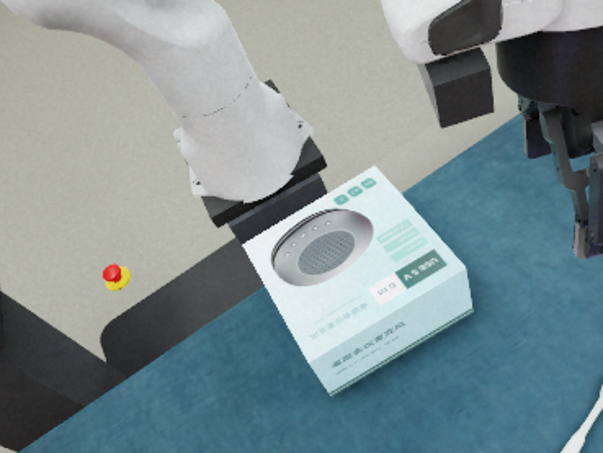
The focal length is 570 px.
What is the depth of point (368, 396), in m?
0.579
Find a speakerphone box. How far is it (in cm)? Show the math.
Location: (334, 301)
Edge pixels: (317, 199), (408, 351)
Apparent size = sqrt((408 - 317)**2 + (351 - 199)**2) = 177 px
Real size ~ 18.6 cm
Distance = focal length * real size / apparent size = 570 * 18.6 / 177 = 59.9 cm
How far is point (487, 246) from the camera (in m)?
0.630
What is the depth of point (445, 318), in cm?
57.4
